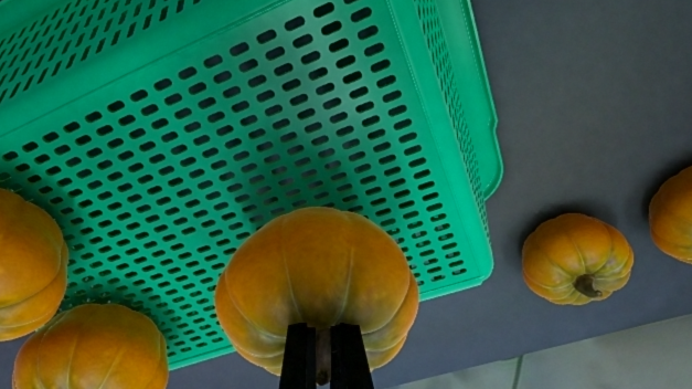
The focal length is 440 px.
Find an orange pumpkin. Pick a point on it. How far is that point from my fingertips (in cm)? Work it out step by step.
Where the fingertips would meet: at (323, 360), depth: about 15.5 cm
Orange pumpkin: at (561, 267), depth: about 32.3 cm
Ahead = object depth - fingertip depth = 32.3 - 15.5 = 16.8 cm
Right of the fingertips: about 18.0 cm
Down from the fingertips: about 0.3 cm
Straight-line distance = sqrt(ahead^2 + right^2 + down^2) = sqrt(16.8^2 + 18.0^2 + 0.3^2) = 24.6 cm
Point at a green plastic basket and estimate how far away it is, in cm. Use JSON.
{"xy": [3, 94], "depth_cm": 20.2}
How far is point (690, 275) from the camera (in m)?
0.397
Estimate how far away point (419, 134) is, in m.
0.192
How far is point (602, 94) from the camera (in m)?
0.293
